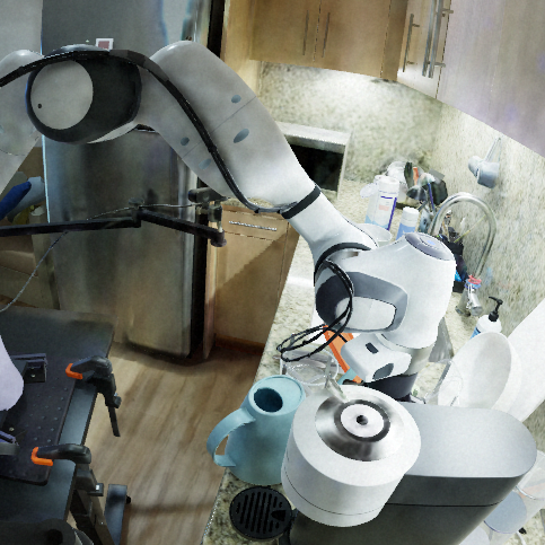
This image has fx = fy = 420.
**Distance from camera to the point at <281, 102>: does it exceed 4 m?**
no

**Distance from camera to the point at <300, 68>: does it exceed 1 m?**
yes

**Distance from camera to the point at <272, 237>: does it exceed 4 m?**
no

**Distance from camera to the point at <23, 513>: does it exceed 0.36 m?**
yes

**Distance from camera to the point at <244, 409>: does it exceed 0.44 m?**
yes

